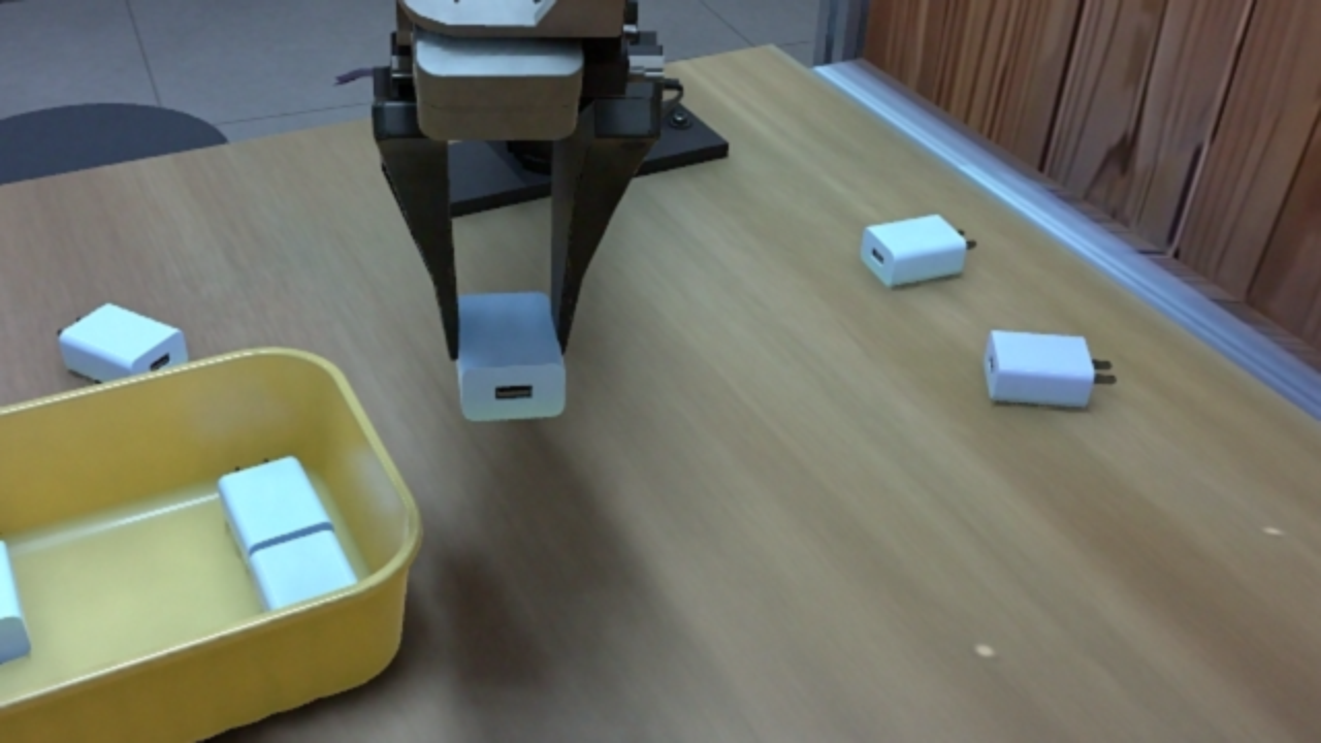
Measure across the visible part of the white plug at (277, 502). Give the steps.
Actual size ~ 3.8 cm
Opposite edges: (229, 527), (311, 486)
Size in the image = sqrt((311 - 229)**2 + (527 - 486)**2) = 92 px
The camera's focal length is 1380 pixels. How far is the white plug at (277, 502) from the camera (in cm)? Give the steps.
Distance = focal length * actual size / size in the image = 1380 * 3.8 / 92 = 57.0 cm
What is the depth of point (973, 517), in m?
0.630
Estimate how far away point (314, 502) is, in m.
0.582
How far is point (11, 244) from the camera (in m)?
0.787
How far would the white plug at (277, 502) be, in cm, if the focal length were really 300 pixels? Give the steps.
Distance = focal length * actual size / size in the image = 300 * 3.8 / 92 = 12.4 cm
